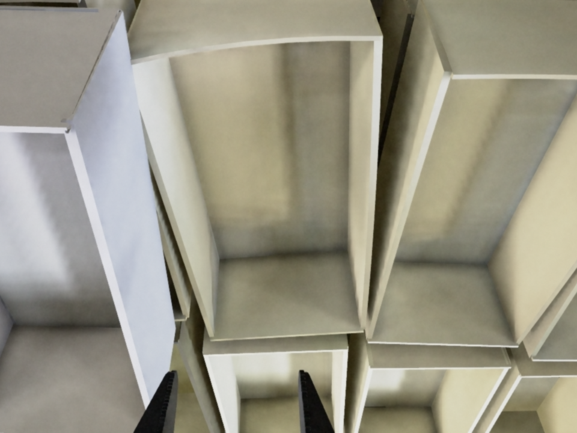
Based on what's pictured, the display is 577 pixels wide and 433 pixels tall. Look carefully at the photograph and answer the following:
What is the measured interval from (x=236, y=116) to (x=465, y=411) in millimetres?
256

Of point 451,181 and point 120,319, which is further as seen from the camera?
point 451,181

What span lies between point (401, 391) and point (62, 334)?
0.273 m

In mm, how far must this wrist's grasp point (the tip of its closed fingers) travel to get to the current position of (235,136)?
133

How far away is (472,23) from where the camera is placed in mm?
185

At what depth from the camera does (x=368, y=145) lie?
189mm

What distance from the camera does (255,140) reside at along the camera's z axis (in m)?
0.243

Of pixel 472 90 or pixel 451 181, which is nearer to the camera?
pixel 472 90

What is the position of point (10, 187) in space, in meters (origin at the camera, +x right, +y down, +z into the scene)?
(-0.099, -0.010, 0.187)

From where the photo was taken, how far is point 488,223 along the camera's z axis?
287 millimetres

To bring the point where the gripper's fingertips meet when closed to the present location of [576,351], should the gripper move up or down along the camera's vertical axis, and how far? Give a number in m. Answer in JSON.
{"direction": "down", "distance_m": 0.031}

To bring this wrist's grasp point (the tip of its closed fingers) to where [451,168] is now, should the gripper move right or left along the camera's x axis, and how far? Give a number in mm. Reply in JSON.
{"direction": "right", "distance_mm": 89}

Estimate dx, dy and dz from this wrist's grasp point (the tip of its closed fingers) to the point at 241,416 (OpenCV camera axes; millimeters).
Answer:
(-24, 116, 284)

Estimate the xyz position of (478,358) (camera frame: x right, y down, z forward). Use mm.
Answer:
(104, 77, 301)

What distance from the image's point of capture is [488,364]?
298 mm

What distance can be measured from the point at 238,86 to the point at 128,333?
0.363 ft

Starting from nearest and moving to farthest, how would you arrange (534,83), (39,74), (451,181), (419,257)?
(39,74)
(534,83)
(451,181)
(419,257)

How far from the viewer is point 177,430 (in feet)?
1.290

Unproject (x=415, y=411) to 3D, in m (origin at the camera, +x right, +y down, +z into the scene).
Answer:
(0.102, 0.156, 0.438)

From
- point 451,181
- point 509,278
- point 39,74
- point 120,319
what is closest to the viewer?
point 39,74

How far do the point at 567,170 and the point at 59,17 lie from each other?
207 mm

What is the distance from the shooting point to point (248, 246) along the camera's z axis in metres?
0.295

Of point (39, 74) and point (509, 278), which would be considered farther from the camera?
point (509, 278)

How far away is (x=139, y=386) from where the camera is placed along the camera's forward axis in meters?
0.191

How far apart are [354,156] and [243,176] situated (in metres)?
0.058

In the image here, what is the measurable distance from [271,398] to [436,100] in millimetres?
317

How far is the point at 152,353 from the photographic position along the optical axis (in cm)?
20.2
